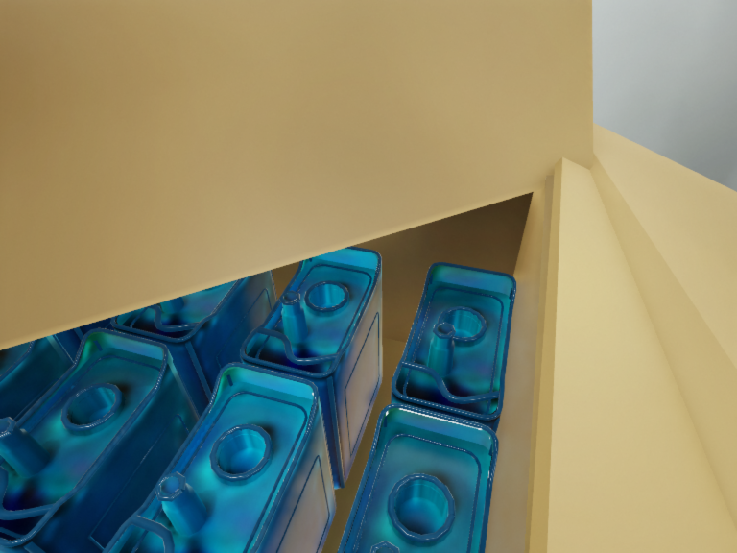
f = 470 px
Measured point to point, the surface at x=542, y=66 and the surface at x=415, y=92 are 6.1cm apart.
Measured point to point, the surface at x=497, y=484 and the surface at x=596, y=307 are 7.1cm apart.
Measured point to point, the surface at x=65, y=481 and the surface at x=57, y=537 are 2.1cm apart.
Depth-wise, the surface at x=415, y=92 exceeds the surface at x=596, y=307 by 8.2cm.
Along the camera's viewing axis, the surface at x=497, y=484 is 16.2cm out.
